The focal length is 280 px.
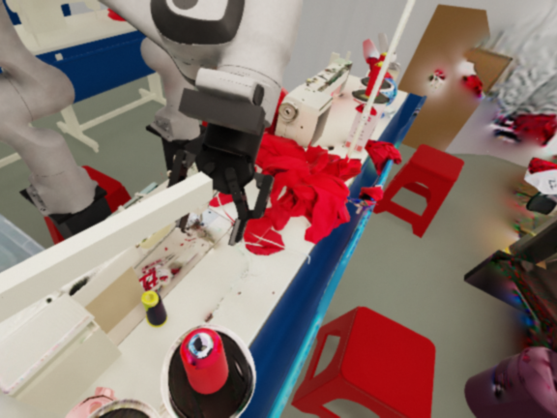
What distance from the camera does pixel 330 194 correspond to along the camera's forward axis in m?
0.933

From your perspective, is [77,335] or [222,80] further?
[77,335]

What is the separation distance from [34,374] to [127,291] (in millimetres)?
222

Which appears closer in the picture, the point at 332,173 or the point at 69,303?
the point at 69,303

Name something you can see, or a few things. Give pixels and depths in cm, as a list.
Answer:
- red fabric [332, 212]: 92.4 cm
- yellow topped thread spool [156, 319]: 59.9 cm
- red thread cone [209, 369]: 28.9 cm

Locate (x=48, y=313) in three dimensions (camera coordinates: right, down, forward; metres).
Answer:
(-0.381, 0.174, 0.421)

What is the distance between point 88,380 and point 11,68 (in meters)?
0.646

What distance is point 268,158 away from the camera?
1064 mm

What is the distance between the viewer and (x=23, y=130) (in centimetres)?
58.8

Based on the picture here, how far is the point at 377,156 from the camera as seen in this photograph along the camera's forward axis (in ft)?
4.169

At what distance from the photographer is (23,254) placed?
0.807 m

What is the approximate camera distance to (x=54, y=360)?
40.4cm

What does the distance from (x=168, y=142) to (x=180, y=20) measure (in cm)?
93.2

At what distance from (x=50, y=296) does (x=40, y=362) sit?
0.105 metres

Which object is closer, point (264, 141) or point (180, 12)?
point (180, 12)

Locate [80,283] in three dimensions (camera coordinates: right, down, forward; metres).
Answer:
(-0.359, 0.134, 0.467)

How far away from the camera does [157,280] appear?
2.293 feet

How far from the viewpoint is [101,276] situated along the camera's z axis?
494mm
